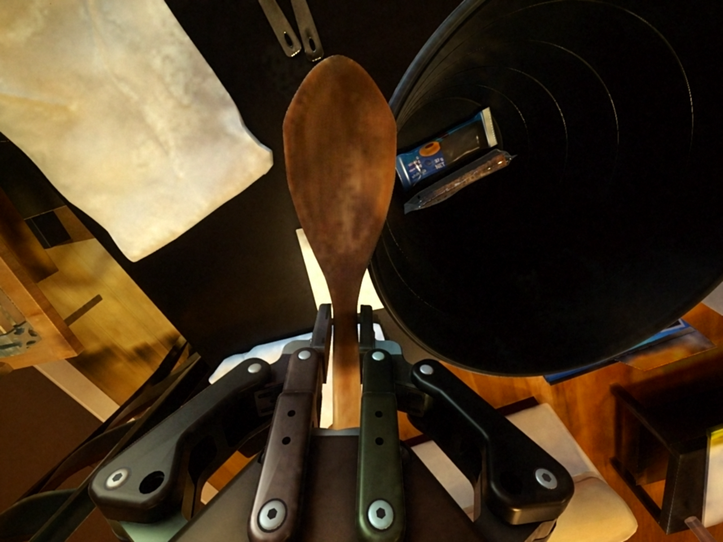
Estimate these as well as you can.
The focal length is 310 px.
farthest of the brown snack bar at x=470, y=173 and the spot at x=253, y=421: brown snack bar at x=470, y=173
depth to the slotted metal spatula at x=308, y=23 (centimeters): 36.0
the small blue packet at x=409, y=170 depth (from camera) (centimeters): 42.3
